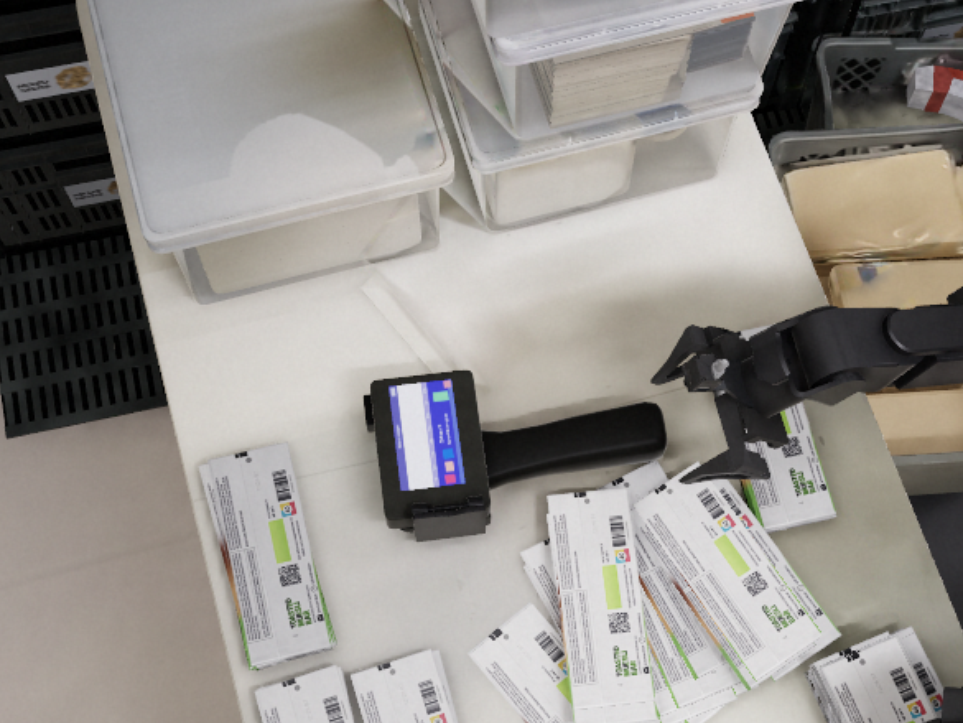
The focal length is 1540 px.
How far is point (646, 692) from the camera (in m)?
1.44
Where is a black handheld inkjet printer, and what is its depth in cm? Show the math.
Pixel: (417, 470)
Edge pixels: (378, 463), (664, 427)
Size in the image = sqrt((664 - 378)**2 + (463 - 427)**2) = 288 px
True size ~ 27.7 cm
Distance = focal length * true size / size in the image = 1540 * 27.7 / 288 = 148.1 cm
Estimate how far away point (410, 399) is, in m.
1.48
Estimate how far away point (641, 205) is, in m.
1.65
